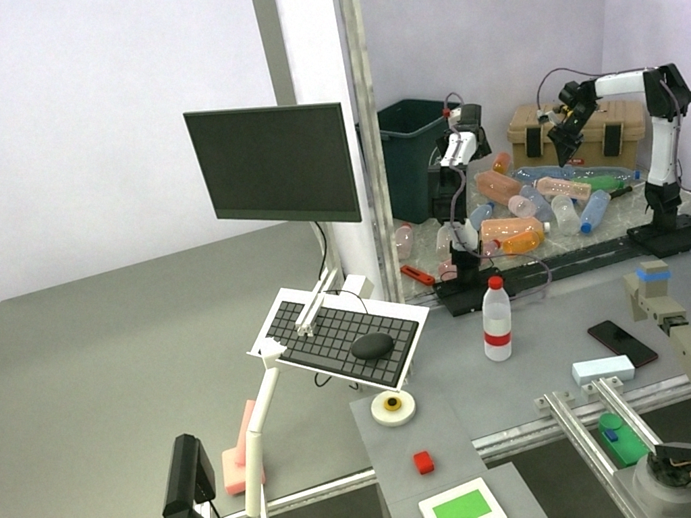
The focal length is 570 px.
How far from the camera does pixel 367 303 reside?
1061mm

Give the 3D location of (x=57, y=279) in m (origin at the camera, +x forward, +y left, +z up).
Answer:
(2.124, 1.065, -0.076)

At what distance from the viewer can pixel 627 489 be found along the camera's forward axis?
98.6cm

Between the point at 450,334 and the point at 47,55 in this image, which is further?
the point at 47,55

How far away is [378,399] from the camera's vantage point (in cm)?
131.7

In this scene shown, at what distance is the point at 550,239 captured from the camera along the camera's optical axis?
178.6cm

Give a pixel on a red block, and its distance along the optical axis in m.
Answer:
(422, 460), 1.146 m

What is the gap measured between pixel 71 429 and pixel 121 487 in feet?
0.928

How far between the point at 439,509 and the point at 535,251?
0.935m

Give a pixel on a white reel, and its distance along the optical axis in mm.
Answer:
(393,405), 1280 mm

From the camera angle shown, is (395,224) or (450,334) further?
(395,224)

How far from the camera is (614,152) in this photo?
6.481 ft

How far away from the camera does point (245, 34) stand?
74.59 inches

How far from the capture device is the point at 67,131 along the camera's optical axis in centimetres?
189.6

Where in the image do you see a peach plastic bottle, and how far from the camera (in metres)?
(554, 186), 1.898 metres

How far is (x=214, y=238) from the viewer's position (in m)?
2.205

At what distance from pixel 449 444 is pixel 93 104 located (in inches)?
60.28

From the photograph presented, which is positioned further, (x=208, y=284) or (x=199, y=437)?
(x=208, y=284)

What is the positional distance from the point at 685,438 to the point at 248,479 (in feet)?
5.319

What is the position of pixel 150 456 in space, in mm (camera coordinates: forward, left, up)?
(1323, 450, -457)
